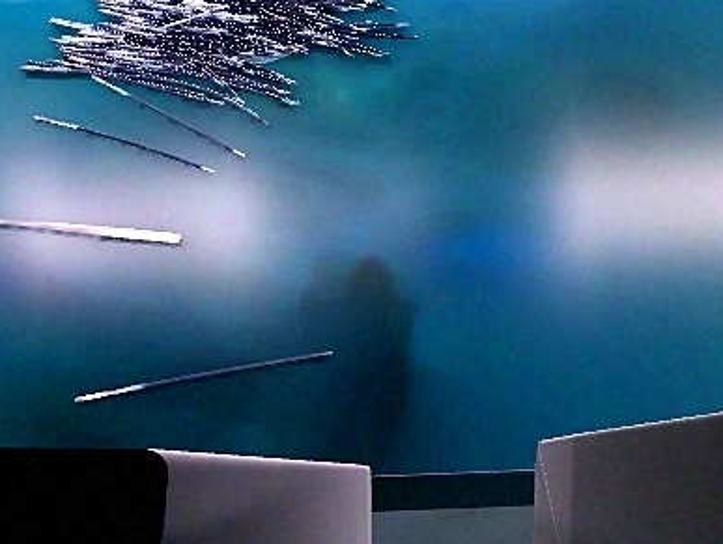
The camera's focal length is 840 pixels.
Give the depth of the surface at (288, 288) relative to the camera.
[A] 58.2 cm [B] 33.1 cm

[B] 33.1 cm

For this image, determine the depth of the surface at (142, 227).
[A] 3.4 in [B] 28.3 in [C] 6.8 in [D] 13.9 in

[D] 13.9 in

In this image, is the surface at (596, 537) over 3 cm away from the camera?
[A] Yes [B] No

[A] Yes

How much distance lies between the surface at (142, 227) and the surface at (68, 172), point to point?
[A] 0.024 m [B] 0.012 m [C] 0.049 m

[C] 0.049 m

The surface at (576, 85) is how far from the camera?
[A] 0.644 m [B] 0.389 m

[B] 0.389 m

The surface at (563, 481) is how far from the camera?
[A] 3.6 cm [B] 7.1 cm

[B] 7.1 cm

